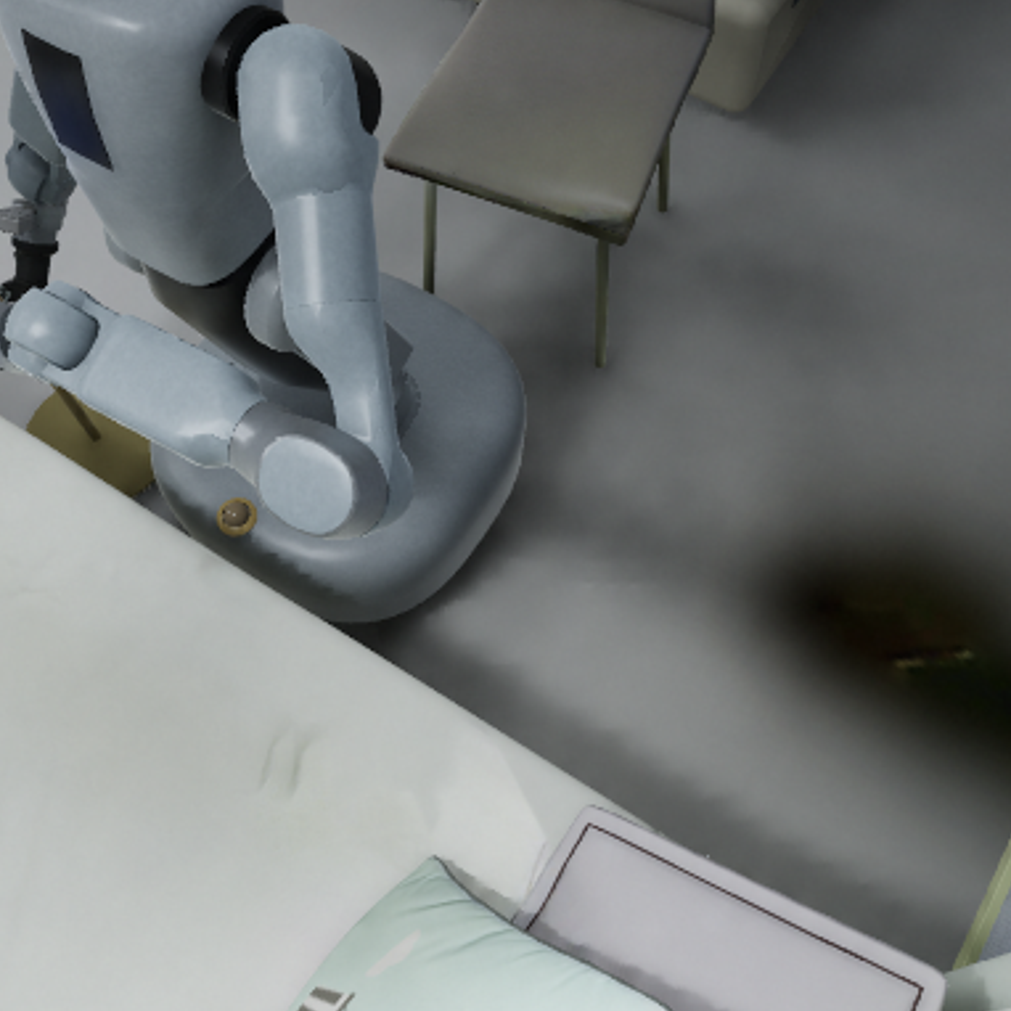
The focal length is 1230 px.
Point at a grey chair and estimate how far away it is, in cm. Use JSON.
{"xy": [599, 123], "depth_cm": 198.2}
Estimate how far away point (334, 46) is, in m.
1.04
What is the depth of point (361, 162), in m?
1.06
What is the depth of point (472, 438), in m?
1.93
